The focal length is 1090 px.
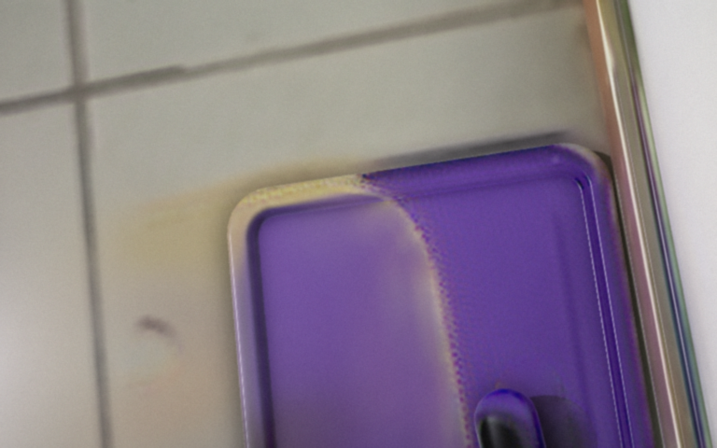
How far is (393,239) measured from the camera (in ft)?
1.419

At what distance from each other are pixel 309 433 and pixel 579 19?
0.654 feet

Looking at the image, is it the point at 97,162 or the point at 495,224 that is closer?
the point at 495,224

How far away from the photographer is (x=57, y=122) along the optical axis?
47.6 cm

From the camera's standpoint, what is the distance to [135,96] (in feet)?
1.549

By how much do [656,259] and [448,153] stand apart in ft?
0.363

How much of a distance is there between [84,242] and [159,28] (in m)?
0.099

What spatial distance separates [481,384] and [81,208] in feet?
0.609

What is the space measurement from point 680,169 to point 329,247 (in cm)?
15.9

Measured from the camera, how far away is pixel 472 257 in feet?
1.397

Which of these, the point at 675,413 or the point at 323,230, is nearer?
the point at 675,413

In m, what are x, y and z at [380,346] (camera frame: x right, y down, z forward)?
(0.009, 0.048, 0.425)

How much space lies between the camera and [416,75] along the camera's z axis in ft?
1.484

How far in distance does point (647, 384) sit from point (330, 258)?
0.131m

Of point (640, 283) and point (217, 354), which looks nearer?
point (640, 283)

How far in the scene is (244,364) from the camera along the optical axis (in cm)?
42.8

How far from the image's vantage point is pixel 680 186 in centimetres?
32.6

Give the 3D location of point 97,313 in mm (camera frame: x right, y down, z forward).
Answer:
(-109, 37, 455)

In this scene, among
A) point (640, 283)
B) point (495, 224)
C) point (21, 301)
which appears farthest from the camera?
point (21, 301)

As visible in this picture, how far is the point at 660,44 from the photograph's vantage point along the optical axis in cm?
32.1

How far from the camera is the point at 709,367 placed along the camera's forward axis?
0.324 meters

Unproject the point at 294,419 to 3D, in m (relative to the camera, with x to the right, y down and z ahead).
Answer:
(-0.025, 0.076, 0.425)

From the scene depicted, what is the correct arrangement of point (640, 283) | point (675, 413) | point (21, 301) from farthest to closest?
point (21, 301)
point (640, 283)
point (675, 413)
